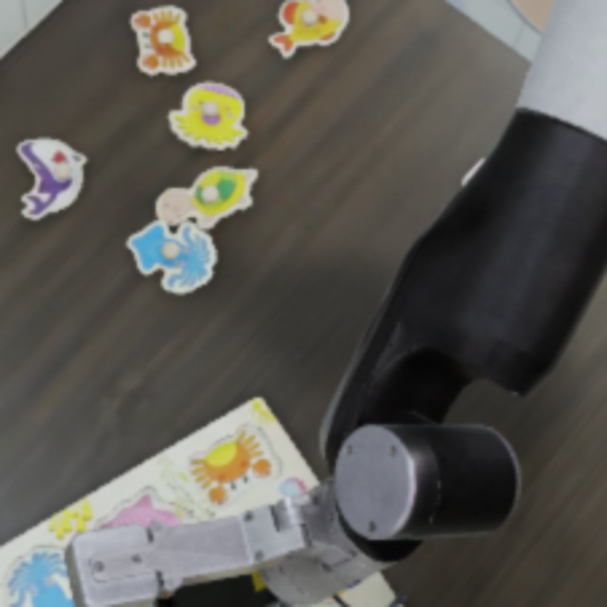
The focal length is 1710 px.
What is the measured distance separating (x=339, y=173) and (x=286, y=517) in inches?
16.66

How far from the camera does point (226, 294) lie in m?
1.220

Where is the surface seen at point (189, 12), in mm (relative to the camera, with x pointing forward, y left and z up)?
(1306, 88, 224)

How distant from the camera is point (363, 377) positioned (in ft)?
2.934

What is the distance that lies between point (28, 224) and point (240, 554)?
1.333 feet

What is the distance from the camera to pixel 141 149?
1.256m

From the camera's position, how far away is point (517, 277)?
85.4cm

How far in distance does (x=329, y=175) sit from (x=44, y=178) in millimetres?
210

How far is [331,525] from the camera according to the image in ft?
2.987

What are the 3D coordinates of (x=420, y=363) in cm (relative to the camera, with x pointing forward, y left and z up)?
(90.0, -6.1, -3.1)

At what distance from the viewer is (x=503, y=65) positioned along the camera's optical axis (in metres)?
1.321

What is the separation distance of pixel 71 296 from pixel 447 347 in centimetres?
41.3

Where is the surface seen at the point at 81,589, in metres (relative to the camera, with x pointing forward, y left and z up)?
(0.873, 0.113, -0.146)

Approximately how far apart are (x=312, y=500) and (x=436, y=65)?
49.9 centimetres

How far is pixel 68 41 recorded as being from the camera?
1284 mm

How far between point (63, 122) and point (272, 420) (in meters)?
0.276

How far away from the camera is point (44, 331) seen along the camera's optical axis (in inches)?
46.94

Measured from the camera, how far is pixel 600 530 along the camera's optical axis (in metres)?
1.186
